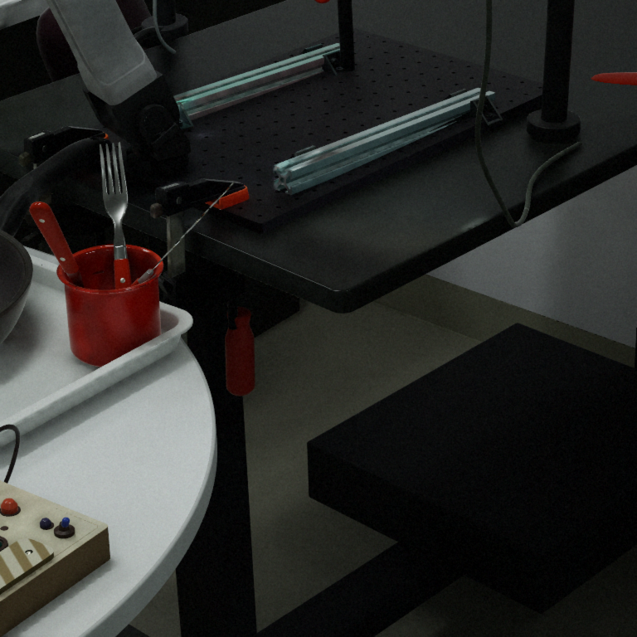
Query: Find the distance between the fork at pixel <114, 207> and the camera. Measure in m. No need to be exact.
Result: Approximately 1.7 metres.
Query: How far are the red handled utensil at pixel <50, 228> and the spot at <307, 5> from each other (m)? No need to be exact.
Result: Approximately 0.9 metres.
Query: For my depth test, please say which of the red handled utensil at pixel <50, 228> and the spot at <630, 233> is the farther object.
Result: The spot at <630, 233>.
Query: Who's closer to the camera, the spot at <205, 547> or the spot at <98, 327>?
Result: The spot at <98, 327>.
